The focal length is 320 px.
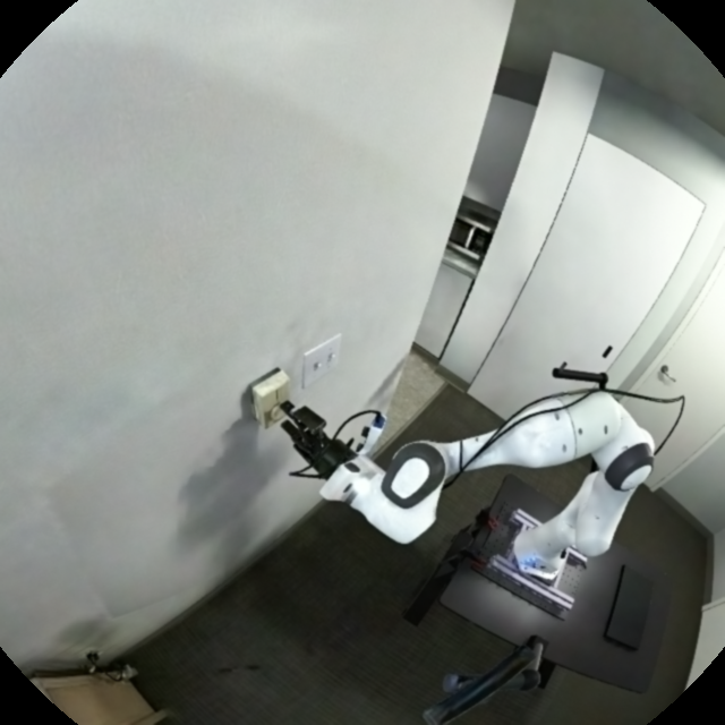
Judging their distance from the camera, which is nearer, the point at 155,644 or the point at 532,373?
the point at 155,644

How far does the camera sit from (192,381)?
0.450 m

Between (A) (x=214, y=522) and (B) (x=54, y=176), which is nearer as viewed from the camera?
(B) (x=54, y=176)

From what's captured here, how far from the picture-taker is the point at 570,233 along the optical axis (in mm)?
1435

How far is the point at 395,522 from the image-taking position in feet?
1.543

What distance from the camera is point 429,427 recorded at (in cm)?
218.1

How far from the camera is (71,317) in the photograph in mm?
242

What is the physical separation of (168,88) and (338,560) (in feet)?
5.914

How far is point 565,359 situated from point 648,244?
927 millimetres

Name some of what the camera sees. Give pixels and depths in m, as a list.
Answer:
- light switch plate (327,346): 0.713 m
- dark rectangular slab (631,598): 0.699 m
- thermostat (267,385): 0.576 m

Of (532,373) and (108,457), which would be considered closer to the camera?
(108,457)

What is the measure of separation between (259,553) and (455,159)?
173.8 centimetres

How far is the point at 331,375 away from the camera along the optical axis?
0.820m

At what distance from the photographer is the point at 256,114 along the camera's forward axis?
277 mm

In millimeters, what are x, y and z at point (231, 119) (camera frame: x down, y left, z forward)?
(-271, 146, 260)

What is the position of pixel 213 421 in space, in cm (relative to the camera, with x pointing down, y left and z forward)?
(11.2, 28.0, 54.4)

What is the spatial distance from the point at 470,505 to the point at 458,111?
1.973 meters

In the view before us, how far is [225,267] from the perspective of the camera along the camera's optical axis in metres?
0.389
